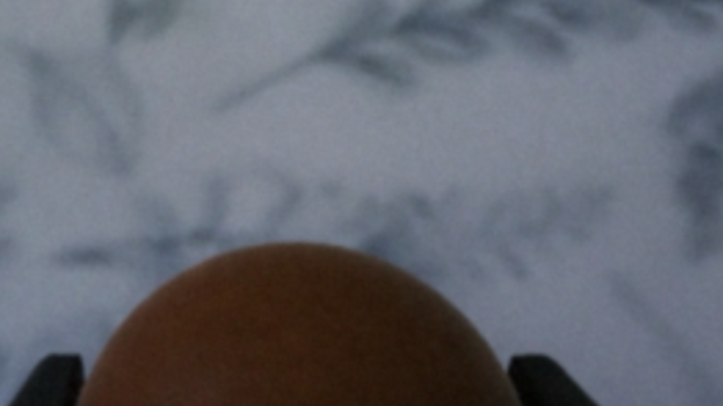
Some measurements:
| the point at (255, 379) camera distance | 7.2 centimeters. |
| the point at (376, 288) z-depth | 7.9 centimeters. |
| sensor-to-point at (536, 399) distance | 8.7 centimeters. |
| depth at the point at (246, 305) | 7.6 centimeters. |
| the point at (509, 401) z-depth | 8.1 centimeters. |
